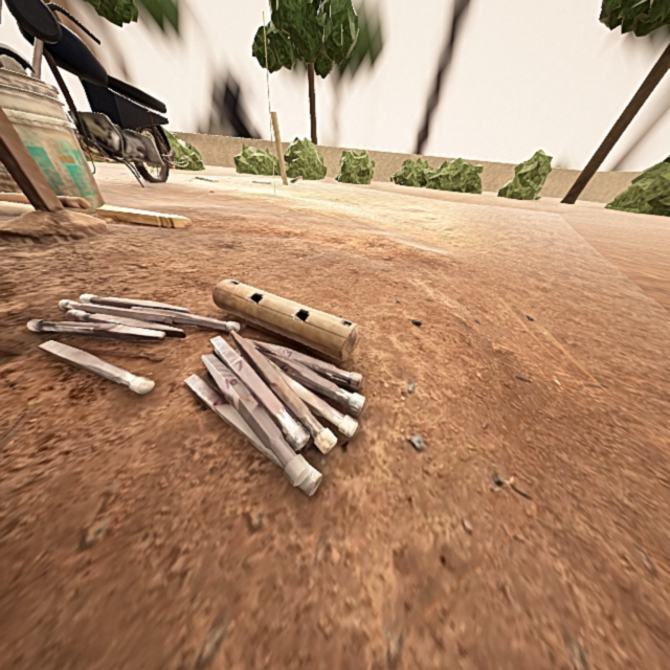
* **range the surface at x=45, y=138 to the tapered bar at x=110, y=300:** 36.5 inches
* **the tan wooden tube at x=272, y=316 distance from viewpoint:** 12.6 inches
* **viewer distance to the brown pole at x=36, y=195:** 20.5 inches
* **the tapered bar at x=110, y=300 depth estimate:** 15.0 inches
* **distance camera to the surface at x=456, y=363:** 14.7 inches
